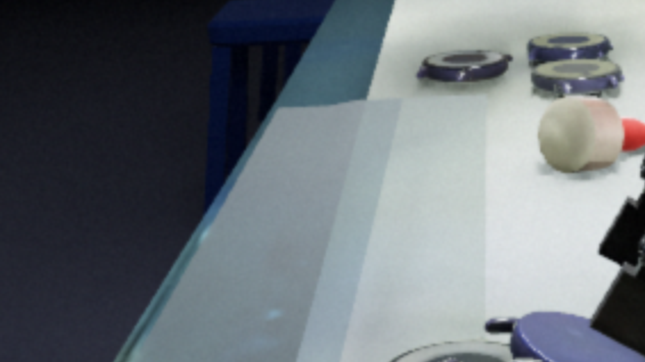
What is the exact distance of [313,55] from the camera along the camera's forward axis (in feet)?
3.056

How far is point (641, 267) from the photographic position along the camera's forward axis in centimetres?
35.7

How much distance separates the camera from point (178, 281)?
1.784 ft

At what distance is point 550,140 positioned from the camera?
63.2 centimetres

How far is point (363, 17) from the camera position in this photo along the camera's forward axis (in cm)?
105.3

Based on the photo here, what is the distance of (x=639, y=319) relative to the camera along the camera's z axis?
1.180ft

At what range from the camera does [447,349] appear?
0.427 m

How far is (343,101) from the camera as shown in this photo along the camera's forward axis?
2.640 feet
